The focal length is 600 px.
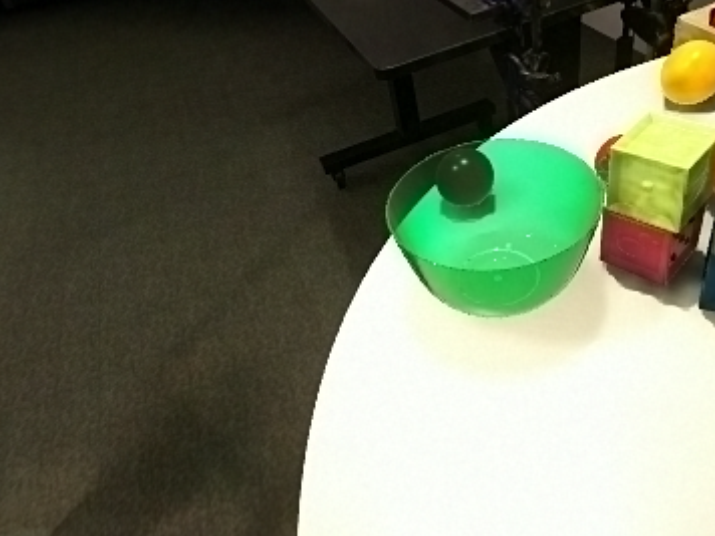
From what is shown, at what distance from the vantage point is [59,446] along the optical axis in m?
1.42

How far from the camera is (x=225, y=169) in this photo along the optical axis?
7.106 ft

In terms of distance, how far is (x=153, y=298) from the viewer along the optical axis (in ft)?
5.70

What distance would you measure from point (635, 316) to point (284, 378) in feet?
3.57

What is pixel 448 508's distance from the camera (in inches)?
13.72

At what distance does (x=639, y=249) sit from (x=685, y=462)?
160 mm

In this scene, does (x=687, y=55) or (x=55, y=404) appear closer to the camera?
(x=687, y=55)

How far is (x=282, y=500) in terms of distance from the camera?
1191 millimetres

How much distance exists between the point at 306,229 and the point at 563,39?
3.499 ft

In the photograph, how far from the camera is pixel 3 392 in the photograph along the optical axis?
1597 mm

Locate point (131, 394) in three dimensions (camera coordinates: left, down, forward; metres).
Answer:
(0.546, 0.310, 1.490)

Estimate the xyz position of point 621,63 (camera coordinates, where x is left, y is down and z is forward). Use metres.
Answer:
(-0.399, -0.307, 0.882)

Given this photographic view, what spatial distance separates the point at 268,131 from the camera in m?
2.30

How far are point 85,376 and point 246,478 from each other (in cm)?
58.8

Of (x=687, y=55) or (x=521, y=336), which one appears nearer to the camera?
(x=521, y=336)

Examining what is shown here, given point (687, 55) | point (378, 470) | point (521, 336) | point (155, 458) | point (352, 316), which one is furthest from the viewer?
point (155, 458)

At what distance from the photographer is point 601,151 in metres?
0.51
